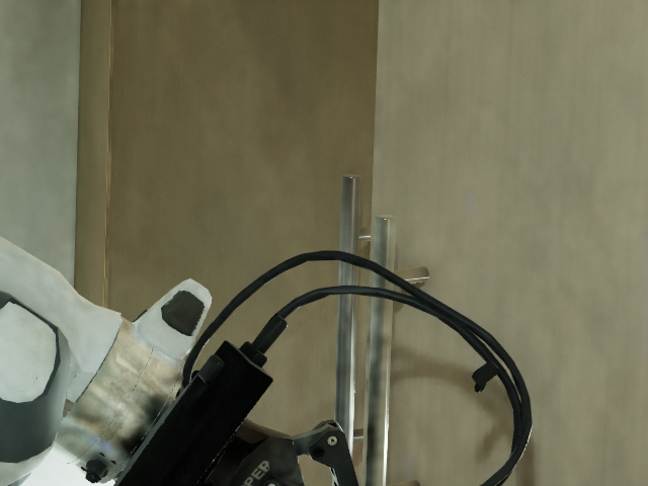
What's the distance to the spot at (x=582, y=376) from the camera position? ~149 cm
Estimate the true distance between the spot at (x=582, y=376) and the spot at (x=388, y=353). ~13 cm
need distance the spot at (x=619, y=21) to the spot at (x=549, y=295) ~16 cm
